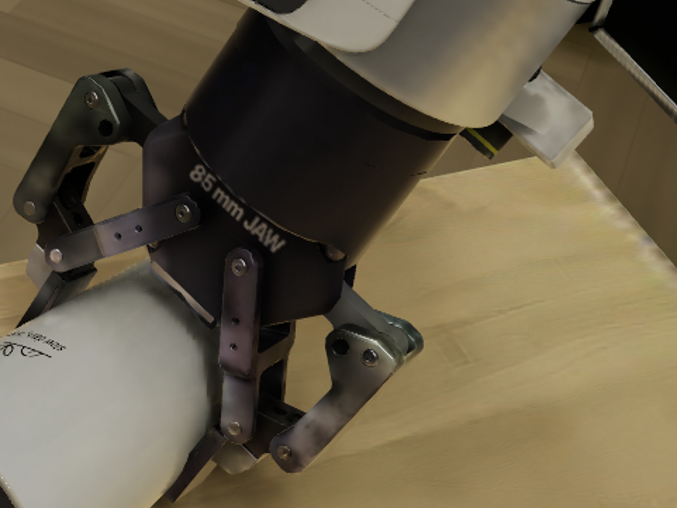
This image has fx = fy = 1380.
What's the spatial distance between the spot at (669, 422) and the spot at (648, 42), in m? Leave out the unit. 1.4
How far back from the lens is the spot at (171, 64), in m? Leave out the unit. 1.8
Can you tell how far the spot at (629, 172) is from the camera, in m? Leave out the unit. 1.8
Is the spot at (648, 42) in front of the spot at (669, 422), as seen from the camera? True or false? false
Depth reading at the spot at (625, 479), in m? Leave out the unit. 0.6
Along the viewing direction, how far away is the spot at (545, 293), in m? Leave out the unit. 0.6
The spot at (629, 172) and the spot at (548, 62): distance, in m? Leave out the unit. 0.2
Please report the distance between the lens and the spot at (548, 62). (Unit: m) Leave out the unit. 2.0
